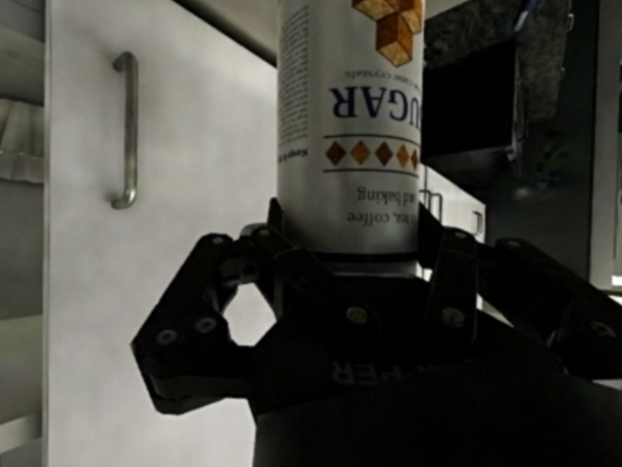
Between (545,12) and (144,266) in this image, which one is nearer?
(144,266)

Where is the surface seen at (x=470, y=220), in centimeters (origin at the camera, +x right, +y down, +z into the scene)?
(72.9, -5.7, 137.3)

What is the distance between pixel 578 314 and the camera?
86 mm

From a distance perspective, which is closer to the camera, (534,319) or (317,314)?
(317,314)

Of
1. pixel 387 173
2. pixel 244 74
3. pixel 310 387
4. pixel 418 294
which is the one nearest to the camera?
pixel 310 387

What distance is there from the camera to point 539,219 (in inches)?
65.54

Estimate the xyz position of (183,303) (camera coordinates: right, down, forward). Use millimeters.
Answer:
(-38, 20, 80)

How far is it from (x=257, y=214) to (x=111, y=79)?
17.0 cm

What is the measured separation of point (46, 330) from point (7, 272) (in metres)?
0.31

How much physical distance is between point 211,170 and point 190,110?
5.4cm

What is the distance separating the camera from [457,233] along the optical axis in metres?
0.12

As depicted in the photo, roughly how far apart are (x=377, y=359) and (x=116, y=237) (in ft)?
0.69

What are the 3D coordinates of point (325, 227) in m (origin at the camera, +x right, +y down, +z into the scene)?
(0.006, -0.002, 0.127)

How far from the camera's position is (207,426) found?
0.27 m

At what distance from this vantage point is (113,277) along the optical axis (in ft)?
0.66

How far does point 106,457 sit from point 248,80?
357 millimetres

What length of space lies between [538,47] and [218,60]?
1237 millimetres

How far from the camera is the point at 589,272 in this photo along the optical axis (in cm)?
155.0

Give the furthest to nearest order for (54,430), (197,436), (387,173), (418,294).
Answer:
(197,436)
(54,430)
(387,173)
(418,294)

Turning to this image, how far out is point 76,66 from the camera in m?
0.18

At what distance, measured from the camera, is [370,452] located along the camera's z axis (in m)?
0.04

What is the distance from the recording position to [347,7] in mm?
124

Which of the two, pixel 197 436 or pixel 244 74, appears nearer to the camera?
pixel 197 436
